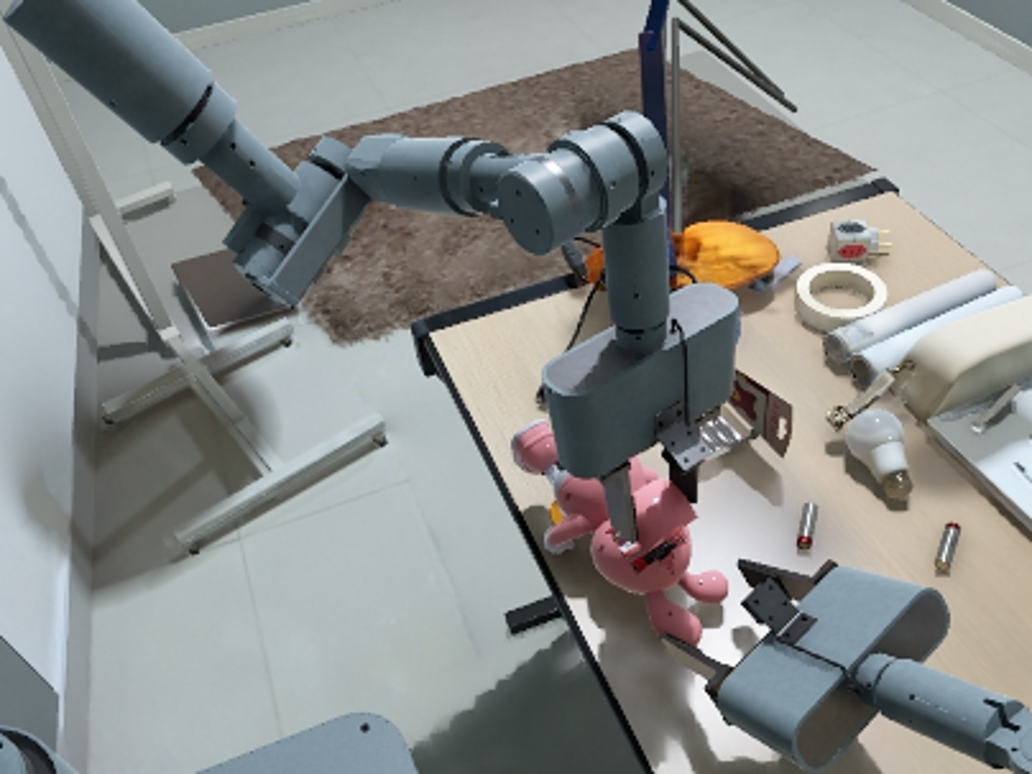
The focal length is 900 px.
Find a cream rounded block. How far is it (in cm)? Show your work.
Position in the image: (959, 346)
Edge pixels: (929, 332), (993, 416)
Size in the image = sqrt((993 - 929)^2 + (416 - 332)^2) = 106 px
Physical size ≈ 10.8 cm
Depth = focal length * physical size / size in the image = 900 * 10.8 / 106 = 91.7 cm
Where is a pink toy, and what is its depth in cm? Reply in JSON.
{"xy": [527, 450], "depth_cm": 83.1}
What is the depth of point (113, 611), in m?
1.803
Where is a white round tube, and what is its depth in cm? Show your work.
Position in the image: (890, 318)
Edge pixels: (825, 352), (995, 280)
Size in the image = sqrt((995 - 825)^2 + (352 - 280)^2) = 185 px
Physical size ≈ 22.1 cm
Depth = focal length * physical size / size in the image = 900 * 22.1 / 185 = 107.5 cm
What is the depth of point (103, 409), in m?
2.144
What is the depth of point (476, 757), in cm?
155.0
